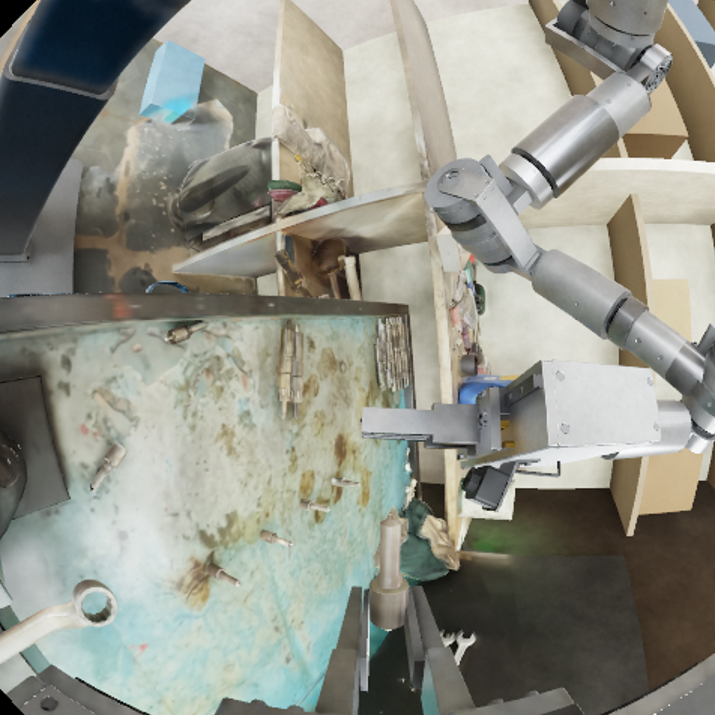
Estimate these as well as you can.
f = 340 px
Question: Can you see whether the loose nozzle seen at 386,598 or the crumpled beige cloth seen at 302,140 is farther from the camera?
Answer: crumpled beige cloth

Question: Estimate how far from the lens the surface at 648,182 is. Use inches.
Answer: 18.8

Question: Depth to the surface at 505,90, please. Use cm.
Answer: 89.1

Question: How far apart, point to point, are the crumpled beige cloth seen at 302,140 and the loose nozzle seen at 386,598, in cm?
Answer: 108.0

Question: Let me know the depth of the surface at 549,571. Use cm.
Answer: 58.2

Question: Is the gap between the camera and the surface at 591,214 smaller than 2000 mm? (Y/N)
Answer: Y

